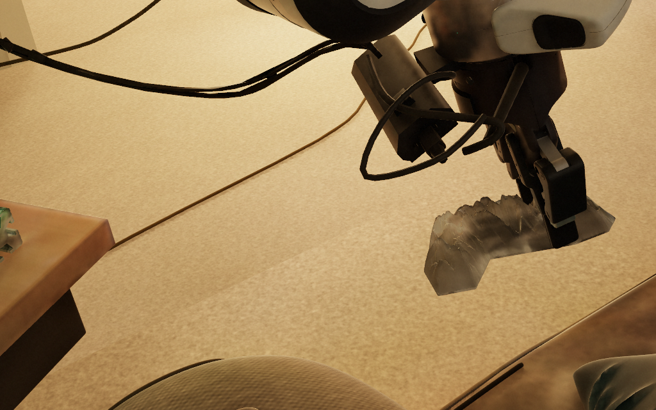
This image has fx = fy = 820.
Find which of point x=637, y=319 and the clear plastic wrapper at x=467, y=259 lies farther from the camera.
point x=637, y=319
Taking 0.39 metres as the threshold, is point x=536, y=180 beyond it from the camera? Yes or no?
Yes.
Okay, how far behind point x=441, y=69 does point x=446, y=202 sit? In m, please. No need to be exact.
1.5
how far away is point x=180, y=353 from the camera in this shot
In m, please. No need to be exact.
1.7
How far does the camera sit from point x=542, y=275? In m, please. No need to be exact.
1.7
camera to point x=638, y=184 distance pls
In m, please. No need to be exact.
2.0
